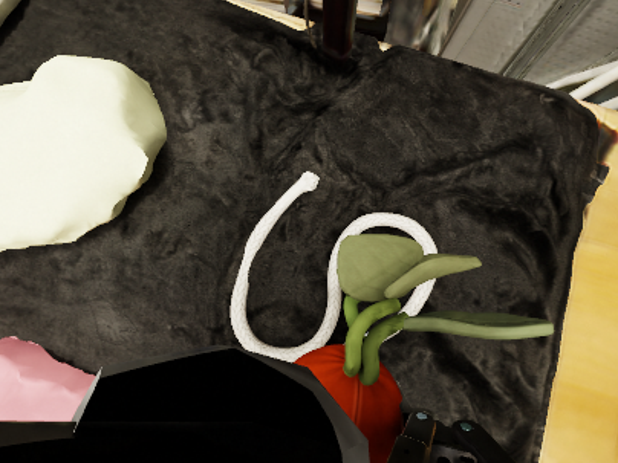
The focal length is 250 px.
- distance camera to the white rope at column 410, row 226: 23.7 cm
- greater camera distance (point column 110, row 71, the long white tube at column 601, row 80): the long white tube at column 601, row 80
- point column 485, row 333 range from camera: 11.8 cm
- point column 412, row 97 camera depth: 26.0 cm
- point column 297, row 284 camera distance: 25.4 cm
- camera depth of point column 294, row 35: 26.8 cm
